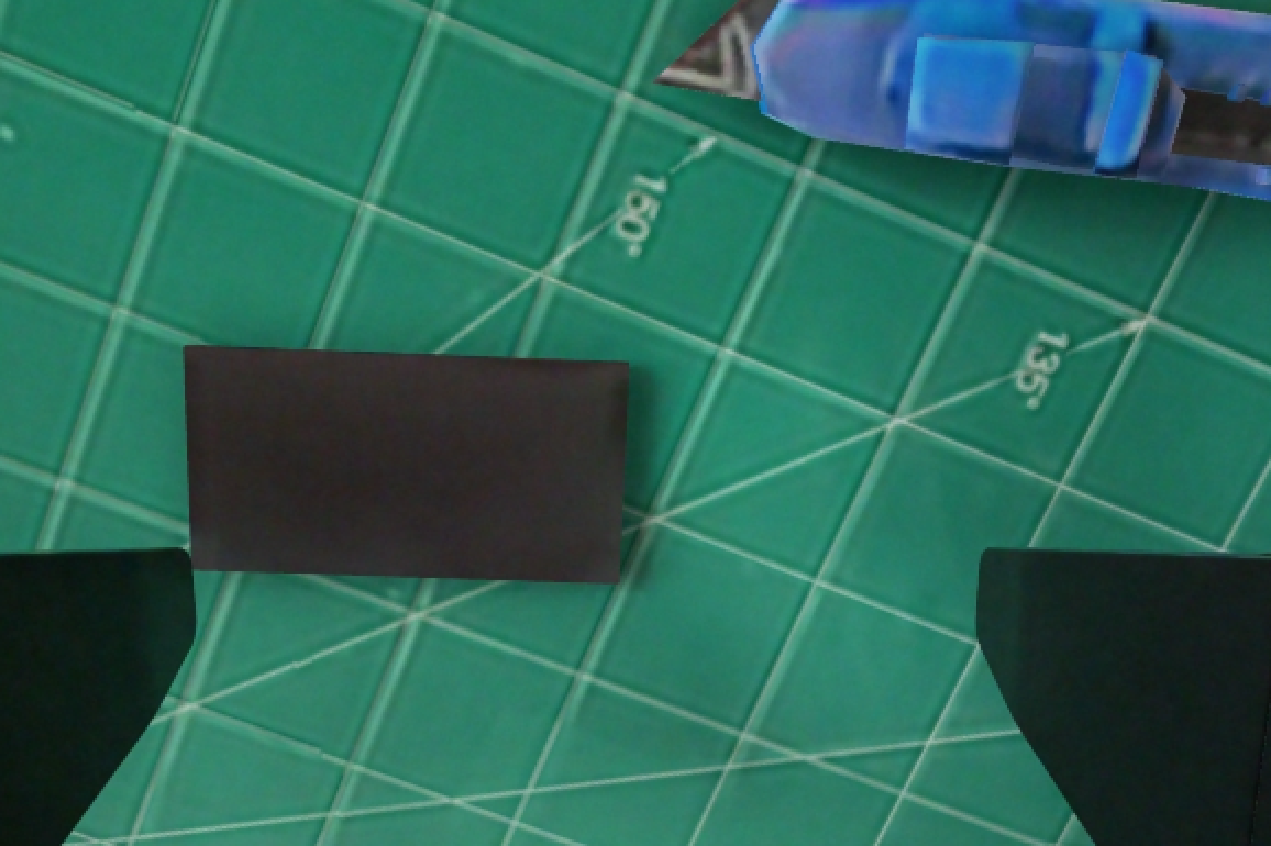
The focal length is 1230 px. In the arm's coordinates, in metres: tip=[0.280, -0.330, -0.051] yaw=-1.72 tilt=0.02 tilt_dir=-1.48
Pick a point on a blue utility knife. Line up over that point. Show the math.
Blue utility knife: pixel (1047, 64)
Spot straight below the gripper: (586, 493)
Error right in the picture ~ 0.055 m
Error up in the picture ~ 0.056 m
Picture right, in the arm's axes = (cos(yaw), sin(yaw)) = (cos(-1.72), sin(-1.72)) = (-0.149, -0.989)
Picture up, in the arm's axes = (-sin(yaw), cos(yaw)) = (0.989, -0.149)
Move = error right * picture right + error up * picture up = 0.055 * (-0.149, -0.989) + 0.056 * (0.989, -0.149) = (0.047, -0.063) m
Goal = tip + move = (0.280, -0.330) + (0.047, -0.063) = (0.327, -0.393) m
Distance to move = sqrt(0.047**2 + (-0.063)**2) = 0.079 m
Lined up to begin with (within 0.02 m)? 0.079 >= 0.02, so no
